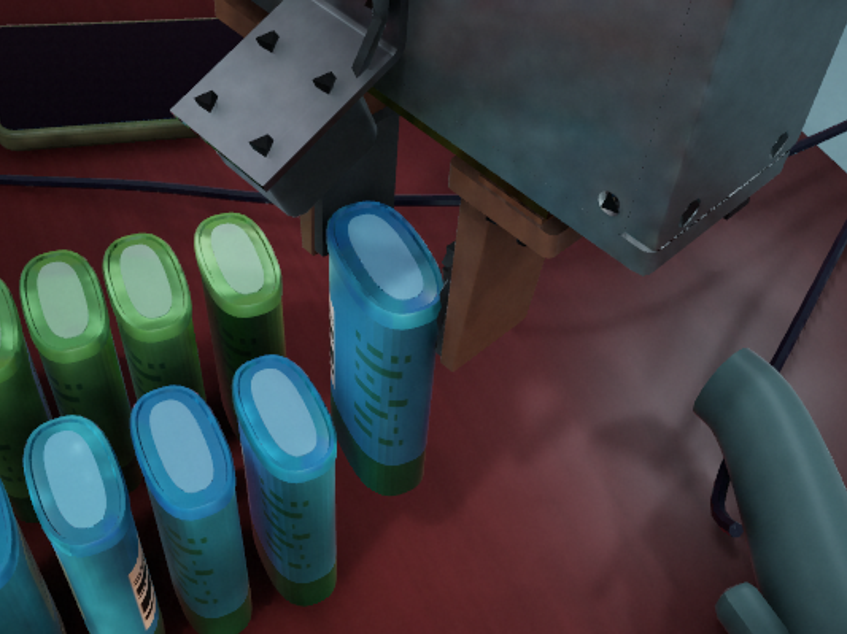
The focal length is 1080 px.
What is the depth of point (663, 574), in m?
0.350
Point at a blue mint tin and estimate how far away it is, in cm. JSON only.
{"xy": [81, 536], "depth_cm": 26.1}
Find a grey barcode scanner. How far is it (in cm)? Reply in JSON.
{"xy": [787, 463], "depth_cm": 32.0}
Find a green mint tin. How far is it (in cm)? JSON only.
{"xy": [164, 350], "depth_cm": 31.0}
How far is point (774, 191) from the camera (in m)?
0.474
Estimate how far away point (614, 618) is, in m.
0.338
